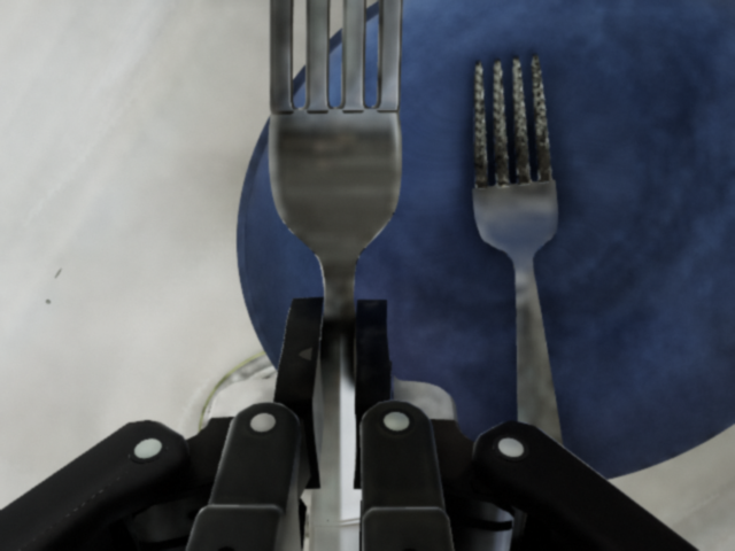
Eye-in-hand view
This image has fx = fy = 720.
The small fork seen at column 516, row 215 or the point at column 256, row 417, farther from camera? The small fork seen at column 516, row 215
what depth is the point at column 637, row 36 at
Answer in centimeters. Approximately 21.9 centimetres
Q: distance between the small fork seen at column 516, row 215 and the point at column 256, row 417, in centimeters? Approximately 15.0 centimetres
Tell me how far into the scene the point at column 136, row 136 sits, measured from the camera. Answer in centimeters. Approximately 25.8 centimetres
Compared to the point at column 83, row 0, how much farther from the lens is the point at column 190, row 193, in centimeters? Approximately 5.1 centimetres
What's the camera depth reading for the point at column 227, row 53, in centimeters? Approximately 24.3 centimetres
Work out how far the point at column 583, row 548 is from the camera's viewpoint. Answer in centimeters. Approximately 10.2 centimetres
Estimate, in the real 3D scene, the distance from the point at column 136, row 136 to the point at column 227, row 53. Answer in centimeters. Approximately 4.6 centimetres
